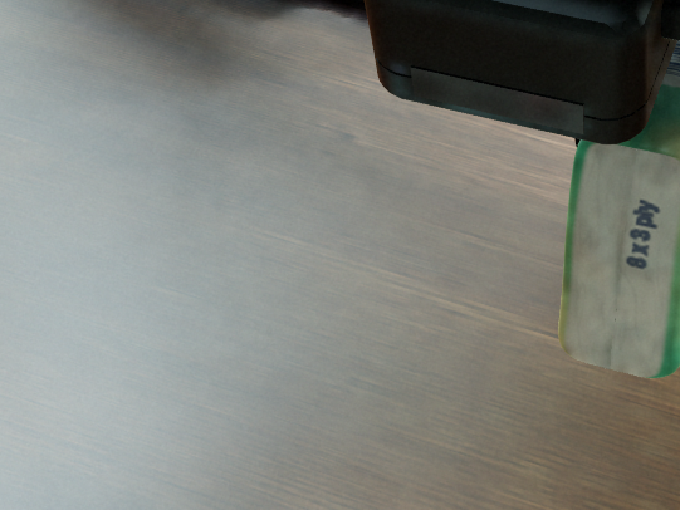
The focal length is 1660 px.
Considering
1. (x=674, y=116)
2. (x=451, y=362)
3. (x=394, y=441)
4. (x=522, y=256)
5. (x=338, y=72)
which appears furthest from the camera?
(x=338, y=72)

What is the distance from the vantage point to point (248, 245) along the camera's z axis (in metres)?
0.456

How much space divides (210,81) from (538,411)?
174 millimetres

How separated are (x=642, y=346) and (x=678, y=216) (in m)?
0.030

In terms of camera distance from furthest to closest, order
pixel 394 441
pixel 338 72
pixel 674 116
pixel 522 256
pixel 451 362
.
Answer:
pixel 338 72
pixel 522 256
pixel 451 362
pixel 394 441
pixel 674 116

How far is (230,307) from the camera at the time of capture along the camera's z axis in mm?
432

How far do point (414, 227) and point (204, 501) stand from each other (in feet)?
0.426

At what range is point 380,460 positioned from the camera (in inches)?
15.37

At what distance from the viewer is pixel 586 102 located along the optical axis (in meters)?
0.228

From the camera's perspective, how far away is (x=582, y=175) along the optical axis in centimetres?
30.6

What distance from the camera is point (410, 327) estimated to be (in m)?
0.434

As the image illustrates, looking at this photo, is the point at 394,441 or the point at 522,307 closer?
the point at 394,441

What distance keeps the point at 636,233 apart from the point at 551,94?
82 mm

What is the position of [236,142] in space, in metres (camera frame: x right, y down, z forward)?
(-0.031, -0.034, 0.499)

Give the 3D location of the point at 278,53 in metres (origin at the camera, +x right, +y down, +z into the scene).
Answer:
(-0.020, -0.066, 0.548)

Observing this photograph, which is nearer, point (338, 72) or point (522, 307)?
point (522, 307)

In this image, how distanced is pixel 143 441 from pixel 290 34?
21.3cm

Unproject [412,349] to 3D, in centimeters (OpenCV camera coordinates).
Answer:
(1.9, 2.4, 42.7)

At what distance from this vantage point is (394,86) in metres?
0.242

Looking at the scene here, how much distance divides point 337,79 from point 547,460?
18.3 cm

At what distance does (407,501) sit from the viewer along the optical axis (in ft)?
1.247

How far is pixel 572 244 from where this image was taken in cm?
31.3

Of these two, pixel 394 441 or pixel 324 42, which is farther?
pixel 324 42
